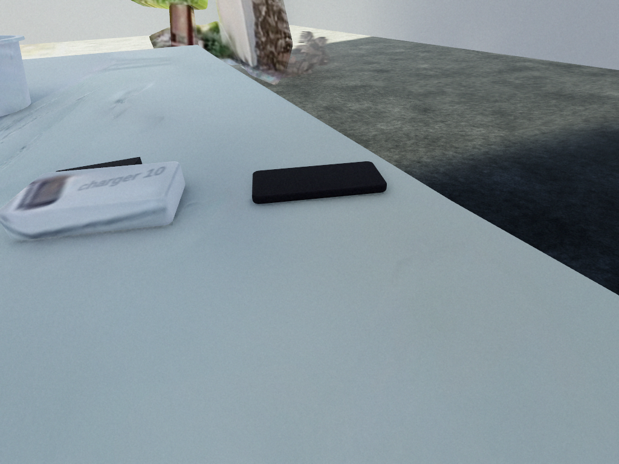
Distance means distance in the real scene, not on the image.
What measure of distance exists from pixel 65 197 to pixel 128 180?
0.178 ft

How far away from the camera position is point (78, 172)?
0.370 m

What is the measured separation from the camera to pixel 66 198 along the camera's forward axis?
320mm

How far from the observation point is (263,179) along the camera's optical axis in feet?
1.259

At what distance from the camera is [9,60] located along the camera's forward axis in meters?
0.688

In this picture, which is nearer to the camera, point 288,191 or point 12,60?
point 288,191

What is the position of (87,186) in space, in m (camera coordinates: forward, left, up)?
(0.339, 0.213, 0.043)

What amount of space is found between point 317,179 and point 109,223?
0.668ft

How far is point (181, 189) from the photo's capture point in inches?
14.74

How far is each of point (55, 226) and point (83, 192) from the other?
0.038 m

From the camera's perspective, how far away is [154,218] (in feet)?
1.058

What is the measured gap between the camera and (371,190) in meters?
0.361

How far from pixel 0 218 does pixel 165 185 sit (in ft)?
0.449

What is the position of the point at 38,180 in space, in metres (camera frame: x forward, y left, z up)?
(0.357, 0.274, 0.052)

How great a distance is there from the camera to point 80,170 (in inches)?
14.71

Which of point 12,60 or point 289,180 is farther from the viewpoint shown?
point 12,60

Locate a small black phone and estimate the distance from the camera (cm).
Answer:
(340, 177), 38.0 cm

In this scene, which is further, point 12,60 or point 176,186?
point 12,60
